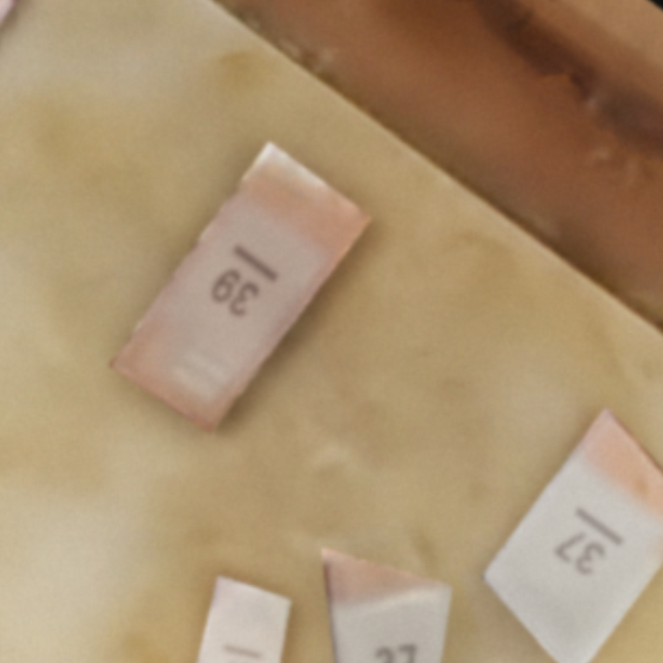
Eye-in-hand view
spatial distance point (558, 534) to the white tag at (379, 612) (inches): 2.2
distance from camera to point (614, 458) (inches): 7.4
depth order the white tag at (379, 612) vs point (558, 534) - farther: point (558, 534)
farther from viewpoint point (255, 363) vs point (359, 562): point (255, 363)
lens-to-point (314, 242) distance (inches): 7.3
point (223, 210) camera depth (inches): 7.4
